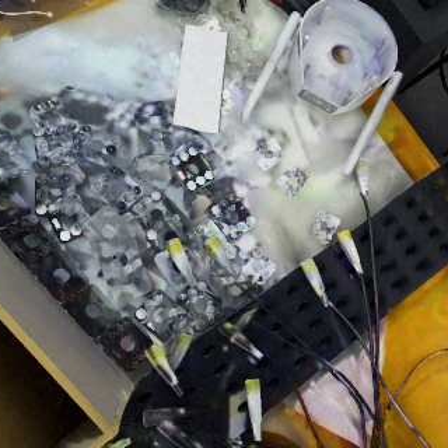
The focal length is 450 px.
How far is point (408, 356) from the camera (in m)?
0.513
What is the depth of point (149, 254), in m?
0.477
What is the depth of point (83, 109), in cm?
49.8
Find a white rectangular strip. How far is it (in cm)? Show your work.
Location: (199, 76)
Endpoints: (179, 76), (223, 81)
Apparent span = sqrt((223 - 179)^2 + (81 - 76)^2) = 44 px
Real span ≈ 5.2 cm
Distance from the camera = focal length * real span / apparent span = 450 * 5.2 / 44 = 53.2 cm
